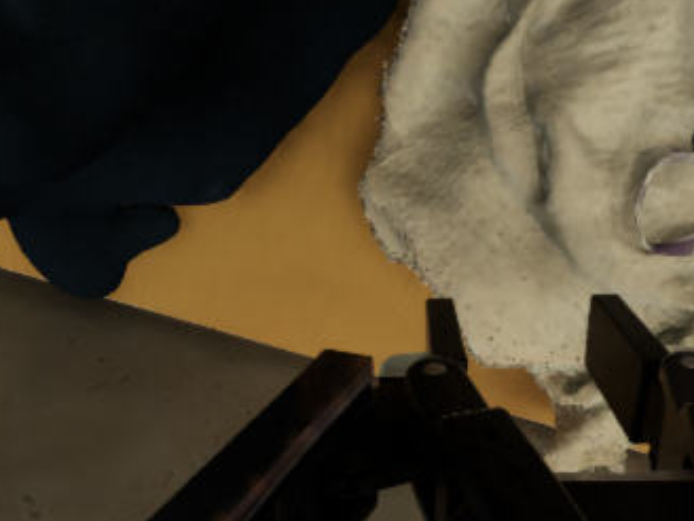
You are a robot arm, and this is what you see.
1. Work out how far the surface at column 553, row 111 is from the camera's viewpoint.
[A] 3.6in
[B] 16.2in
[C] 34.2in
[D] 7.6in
[D]
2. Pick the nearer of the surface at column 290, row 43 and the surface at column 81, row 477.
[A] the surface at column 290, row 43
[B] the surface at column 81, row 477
[A]
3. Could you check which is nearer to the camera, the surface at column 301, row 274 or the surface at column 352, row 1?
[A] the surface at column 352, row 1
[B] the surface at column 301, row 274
[A]
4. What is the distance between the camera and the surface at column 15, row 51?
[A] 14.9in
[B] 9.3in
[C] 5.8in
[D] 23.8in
[C]
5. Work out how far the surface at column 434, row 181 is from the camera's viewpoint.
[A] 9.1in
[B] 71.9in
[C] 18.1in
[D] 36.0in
[A]
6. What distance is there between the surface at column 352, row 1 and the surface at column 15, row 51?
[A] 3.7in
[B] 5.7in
[A]
